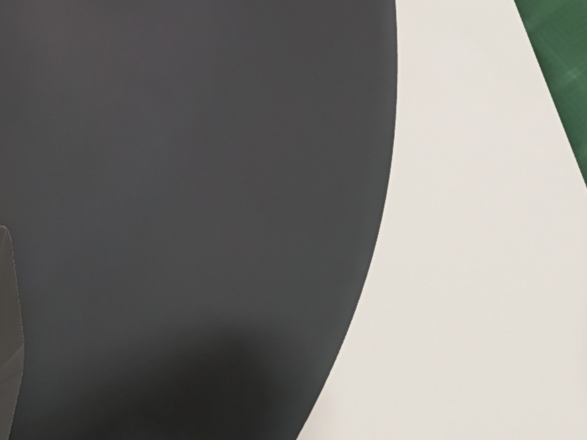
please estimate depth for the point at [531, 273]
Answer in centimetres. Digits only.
13.4

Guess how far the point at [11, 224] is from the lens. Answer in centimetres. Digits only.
14.3

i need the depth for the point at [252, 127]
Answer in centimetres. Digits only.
14.3

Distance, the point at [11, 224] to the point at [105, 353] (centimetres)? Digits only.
2.4

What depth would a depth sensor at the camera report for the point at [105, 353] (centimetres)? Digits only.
13.7

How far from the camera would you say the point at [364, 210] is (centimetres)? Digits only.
13.8

